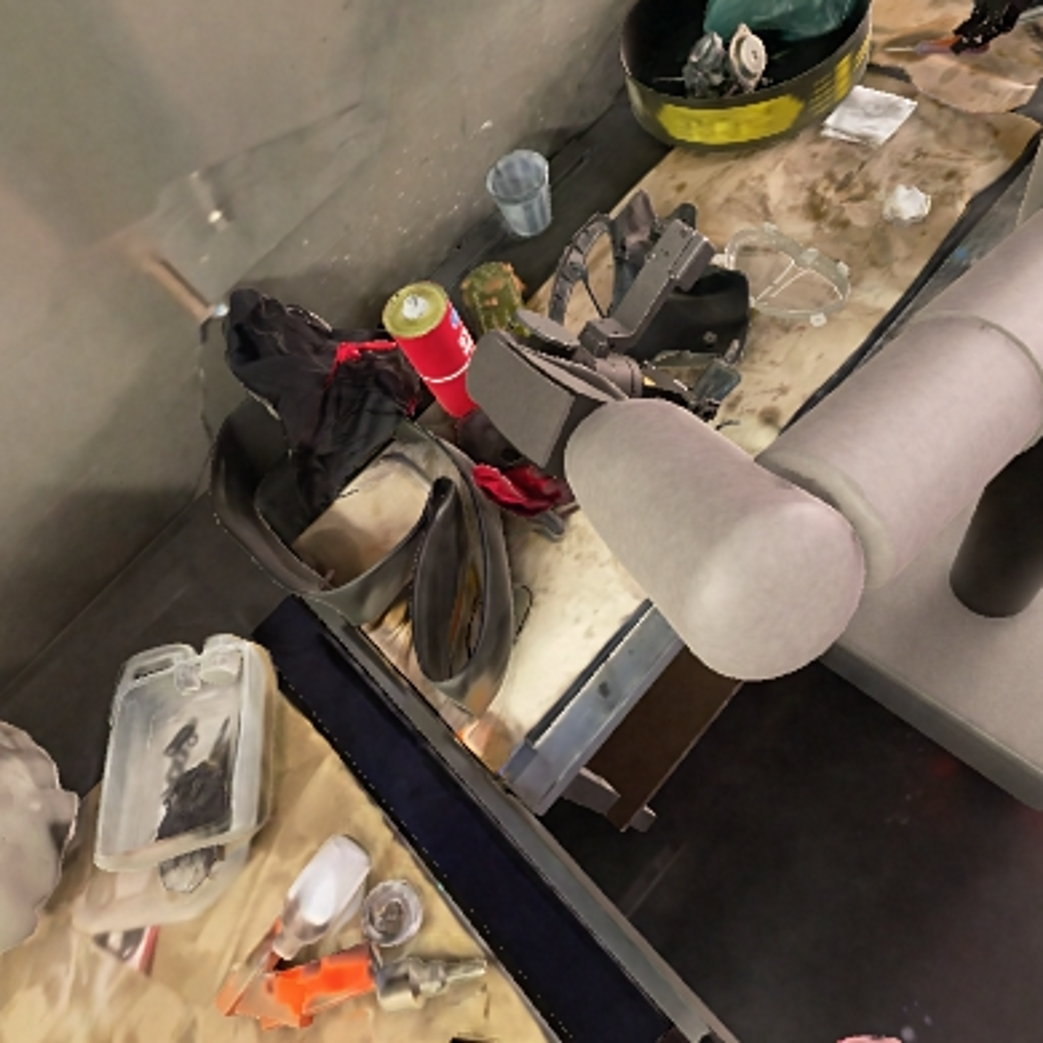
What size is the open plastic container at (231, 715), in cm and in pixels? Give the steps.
True size ~ 24.5 cm
Edge pixels: (180, 855), (192, 647)
Size in the image = sqrt((192 - 180)**2 + (855 - 647)**2) = 208 px
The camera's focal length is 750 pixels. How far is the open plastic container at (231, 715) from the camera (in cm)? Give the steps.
Depth = focal length * true size / size in the image = 750 * 24.5 / 208 = 88.3 cm
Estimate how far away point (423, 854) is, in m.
0.809
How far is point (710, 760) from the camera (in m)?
1.521
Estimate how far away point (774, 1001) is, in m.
1.312
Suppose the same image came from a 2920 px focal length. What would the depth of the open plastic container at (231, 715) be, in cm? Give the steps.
Depth = focal length * true size / size in the image = 2920 * 24.5 / 208 = 343.9 cm
